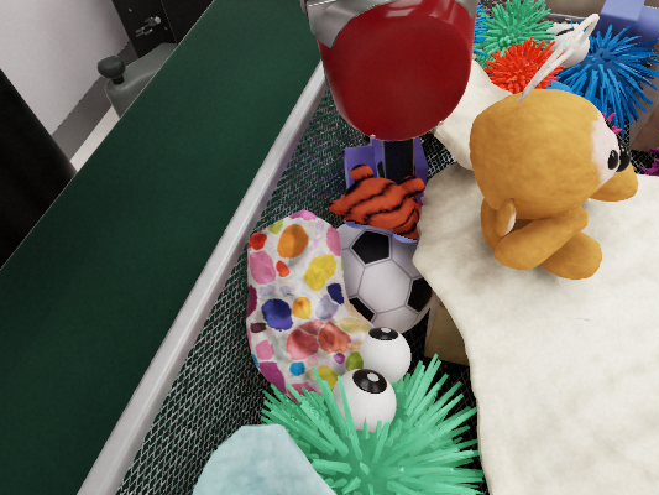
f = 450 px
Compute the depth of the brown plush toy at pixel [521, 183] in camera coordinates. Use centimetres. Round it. 13 cm
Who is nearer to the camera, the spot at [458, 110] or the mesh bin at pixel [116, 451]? The mesh bin at pixel [116, 451]
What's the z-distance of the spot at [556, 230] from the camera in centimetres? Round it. 14 cm
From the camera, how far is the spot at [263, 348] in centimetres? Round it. 17 cm
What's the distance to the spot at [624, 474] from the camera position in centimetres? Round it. 15 cm
